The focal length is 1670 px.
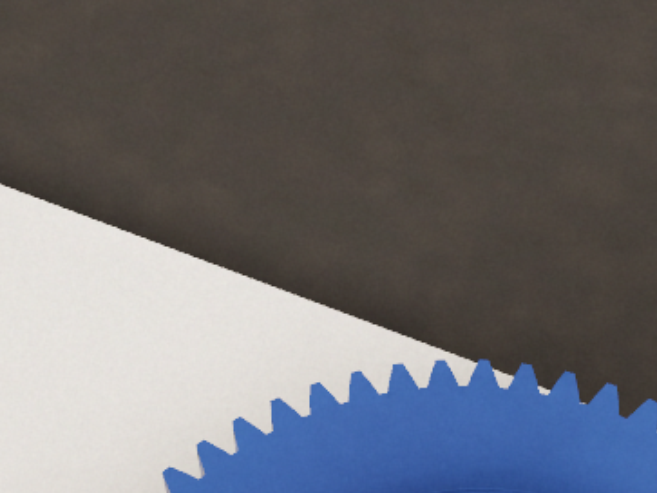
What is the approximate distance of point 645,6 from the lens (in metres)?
0.21

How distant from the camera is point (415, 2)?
8.18 inches

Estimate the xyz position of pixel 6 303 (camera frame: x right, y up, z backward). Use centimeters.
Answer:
(-3.4, -0.6, -17.7)

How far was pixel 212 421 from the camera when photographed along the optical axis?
0.17m

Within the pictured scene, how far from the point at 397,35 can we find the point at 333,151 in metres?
0.02

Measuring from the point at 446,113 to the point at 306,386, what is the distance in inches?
1.73

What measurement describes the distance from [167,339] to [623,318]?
51 millimetres

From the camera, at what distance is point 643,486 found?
12.3cm

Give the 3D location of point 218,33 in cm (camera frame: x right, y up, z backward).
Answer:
(-1.4, 2.6, -20.5)

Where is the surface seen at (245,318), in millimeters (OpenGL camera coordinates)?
(-9, -8, -176)

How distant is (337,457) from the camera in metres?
0.12

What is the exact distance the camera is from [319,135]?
198mm

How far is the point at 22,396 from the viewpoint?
171mm

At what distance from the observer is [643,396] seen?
0.18 m

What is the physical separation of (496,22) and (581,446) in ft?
0.30

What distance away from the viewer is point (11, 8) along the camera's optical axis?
0.21 m

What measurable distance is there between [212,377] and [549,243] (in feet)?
0.14
